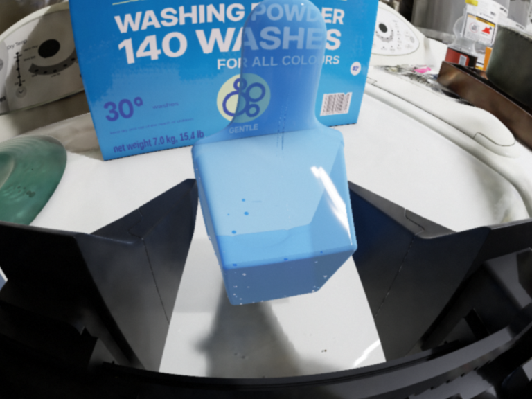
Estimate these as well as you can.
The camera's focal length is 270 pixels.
Q1. I'm curious how wide the blue measuring cup at x=247, y=204 is.
A1. 5.7cm

Q2. Please identify which of the gray saucepan at x=512, y=57 and the clear bottle at x=466, y=52 is nearest the camera.
A2. the gray saucepan

